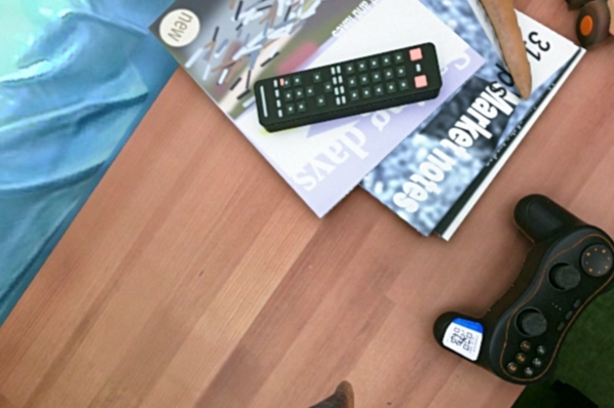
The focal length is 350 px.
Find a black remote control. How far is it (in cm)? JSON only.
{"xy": [313, 87], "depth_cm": 30.3}
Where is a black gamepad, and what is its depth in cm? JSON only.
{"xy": [520, 344], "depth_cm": 26.2}
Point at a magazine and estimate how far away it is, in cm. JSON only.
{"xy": [449, 134], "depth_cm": 31.0}
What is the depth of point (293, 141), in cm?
32.1
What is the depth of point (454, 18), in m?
0.32
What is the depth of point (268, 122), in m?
0.31
